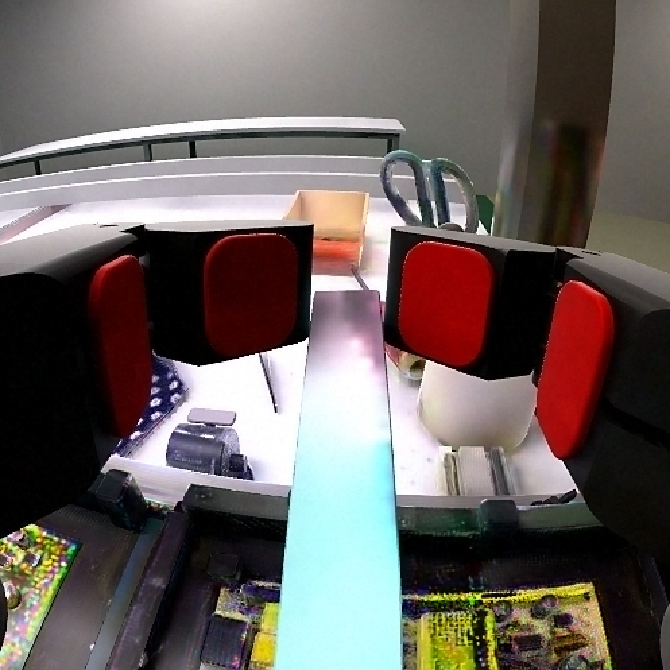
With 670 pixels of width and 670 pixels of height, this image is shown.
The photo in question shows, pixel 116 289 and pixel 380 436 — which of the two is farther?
pixel 380 436

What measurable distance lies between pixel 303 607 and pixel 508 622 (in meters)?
0.101

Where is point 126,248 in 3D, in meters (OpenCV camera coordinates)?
(-0.043, -0.018, 0.080)

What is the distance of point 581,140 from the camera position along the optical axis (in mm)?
281

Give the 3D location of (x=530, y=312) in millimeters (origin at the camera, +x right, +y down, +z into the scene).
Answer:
(56, -6, 113)

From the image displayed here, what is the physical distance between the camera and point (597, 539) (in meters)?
0.147

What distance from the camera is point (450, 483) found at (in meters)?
0.238

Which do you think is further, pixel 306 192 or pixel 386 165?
pixel 306 192

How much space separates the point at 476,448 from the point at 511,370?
162 millimetres

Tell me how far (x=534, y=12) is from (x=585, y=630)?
386 mm

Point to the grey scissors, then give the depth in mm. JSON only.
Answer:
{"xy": [456, 174], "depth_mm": 344}

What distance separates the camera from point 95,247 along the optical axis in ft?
0.229

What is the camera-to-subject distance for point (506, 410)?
0.855ft

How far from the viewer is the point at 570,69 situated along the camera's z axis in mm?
251

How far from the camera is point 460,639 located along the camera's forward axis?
11.0 centimetres

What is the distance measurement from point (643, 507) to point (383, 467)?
60 millimetres

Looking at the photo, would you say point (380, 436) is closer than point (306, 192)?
Yes

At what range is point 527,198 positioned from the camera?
0.314m
